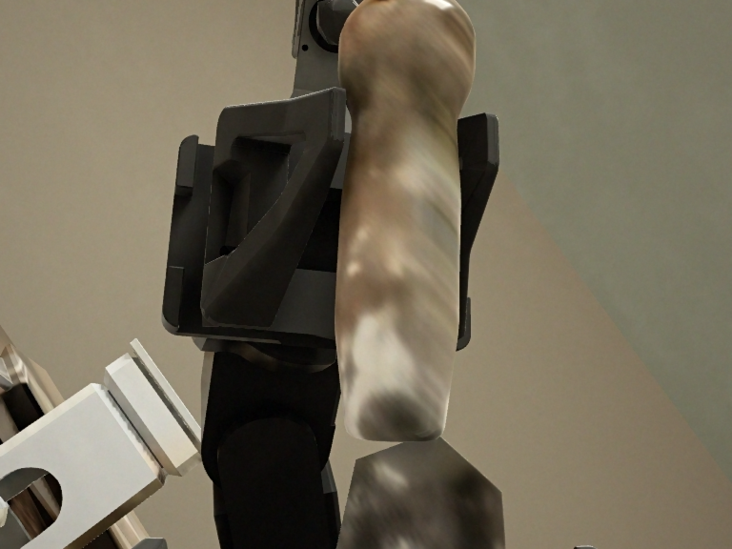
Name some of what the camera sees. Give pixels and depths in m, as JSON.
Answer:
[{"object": "scraper", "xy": [417, 503], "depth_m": 0.173}]

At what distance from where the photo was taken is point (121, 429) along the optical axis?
61.2 cm

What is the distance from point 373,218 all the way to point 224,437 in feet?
0.62

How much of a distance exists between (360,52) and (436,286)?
0.06 m

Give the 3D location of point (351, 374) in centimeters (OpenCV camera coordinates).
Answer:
(-0.3, 2.1, 16.4)

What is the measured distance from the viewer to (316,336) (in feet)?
0.81

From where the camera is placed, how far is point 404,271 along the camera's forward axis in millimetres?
161

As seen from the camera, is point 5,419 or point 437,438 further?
point 5,419

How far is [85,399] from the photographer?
2.004 feet

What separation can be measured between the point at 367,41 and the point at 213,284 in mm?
83

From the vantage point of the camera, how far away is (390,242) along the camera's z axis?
6.37 inches

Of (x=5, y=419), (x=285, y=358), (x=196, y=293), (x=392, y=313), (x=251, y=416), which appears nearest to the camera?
(x=392, y=313)

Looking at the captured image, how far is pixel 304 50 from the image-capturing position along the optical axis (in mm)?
284

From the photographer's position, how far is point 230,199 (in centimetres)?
22.9

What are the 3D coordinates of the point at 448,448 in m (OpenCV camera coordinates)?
(0.019, 0.040, 0.174)

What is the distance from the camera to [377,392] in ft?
0.53

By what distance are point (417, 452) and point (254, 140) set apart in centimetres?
10.2

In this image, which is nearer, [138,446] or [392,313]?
[392,313]
